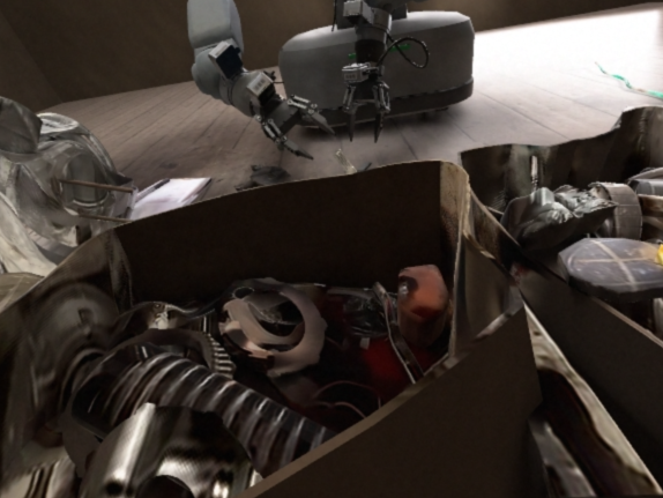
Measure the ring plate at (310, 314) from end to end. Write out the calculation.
True span ≈ 9.4 cm
Opposite edges: (223, 339), (318, 311)
Apparent span = √((318 − 223)² + (339 − 311)²) = 99 px
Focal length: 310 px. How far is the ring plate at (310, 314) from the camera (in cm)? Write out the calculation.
Distance from the camera = focal length × true span ÷ apparent span = 310 × 9.4 ÷ 99 = 29.4 cm
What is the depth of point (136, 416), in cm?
18.4
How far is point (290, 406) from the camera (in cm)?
26.1
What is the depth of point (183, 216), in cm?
30.8
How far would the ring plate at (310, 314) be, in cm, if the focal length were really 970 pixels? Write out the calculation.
Distance from the camera = focal length × true span ÷ apparent span = 970 × 9.4 ÷ 99 = 92.1 cm
